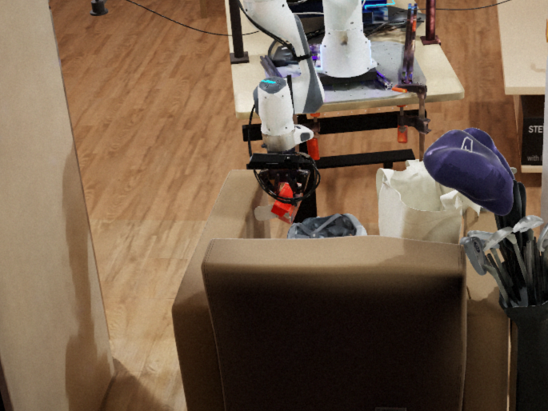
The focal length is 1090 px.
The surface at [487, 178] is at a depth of 2.17 m.
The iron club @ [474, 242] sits 2.29 m from the camera.
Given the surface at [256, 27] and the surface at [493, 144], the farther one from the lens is the surface at [256, 27].
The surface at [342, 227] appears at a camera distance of 3.01 m.
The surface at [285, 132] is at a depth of 2.79 m.
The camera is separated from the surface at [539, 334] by 2.34 m.
